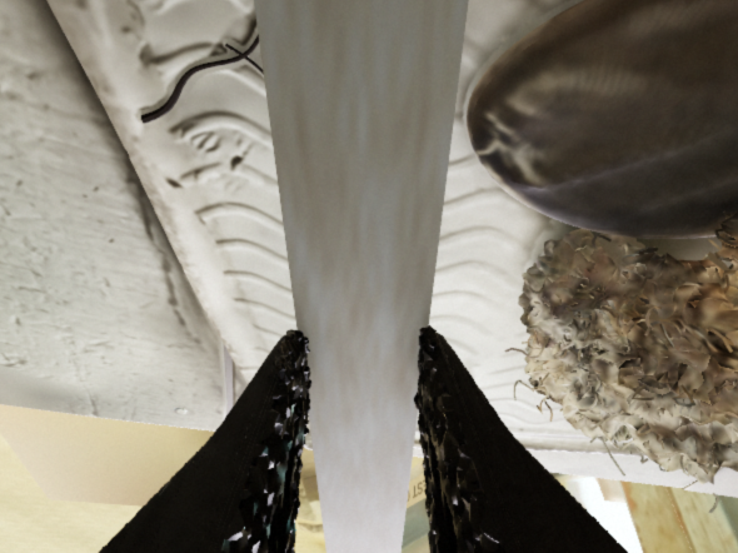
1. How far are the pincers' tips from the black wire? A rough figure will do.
Approx. 10 centimeters
